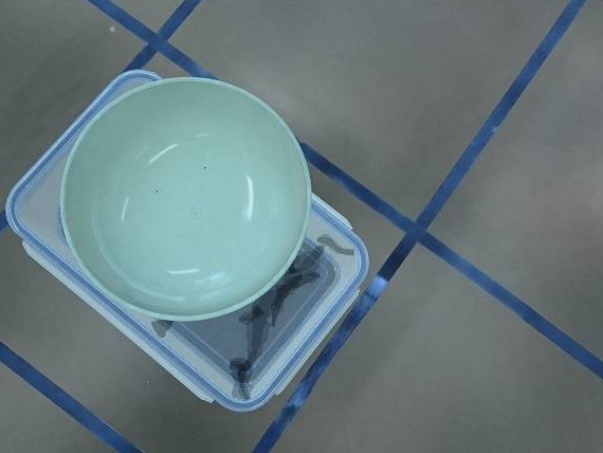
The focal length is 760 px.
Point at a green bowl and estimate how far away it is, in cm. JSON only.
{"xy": [147, 185], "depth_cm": 46.2}
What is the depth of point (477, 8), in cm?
58.9
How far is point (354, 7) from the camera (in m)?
0.582
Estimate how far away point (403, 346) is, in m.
0.537
